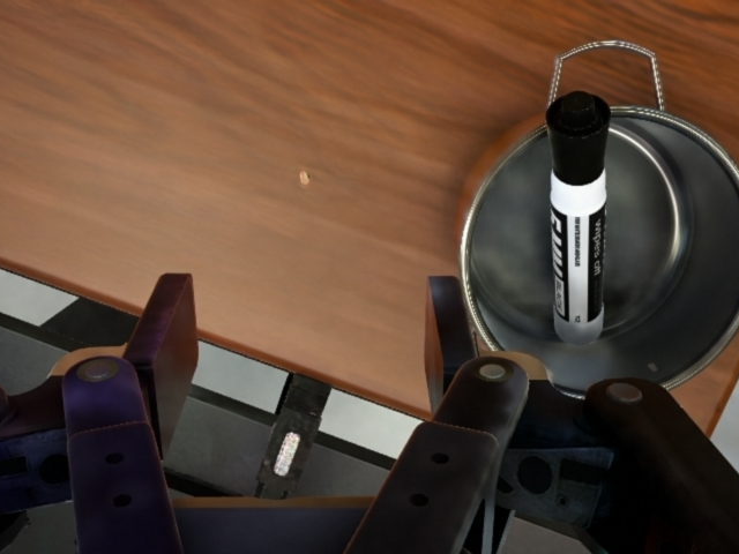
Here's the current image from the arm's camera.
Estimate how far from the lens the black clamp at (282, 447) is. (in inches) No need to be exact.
14 inches.

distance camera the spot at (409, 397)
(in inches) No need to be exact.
15 inches.

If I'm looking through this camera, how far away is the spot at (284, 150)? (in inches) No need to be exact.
14 inches.

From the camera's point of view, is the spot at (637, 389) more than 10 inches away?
No.

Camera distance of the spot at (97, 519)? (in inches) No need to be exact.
5 inches.

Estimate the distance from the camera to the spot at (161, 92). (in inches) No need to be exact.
14 inches.

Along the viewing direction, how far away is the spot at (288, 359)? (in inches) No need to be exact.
15 inches.

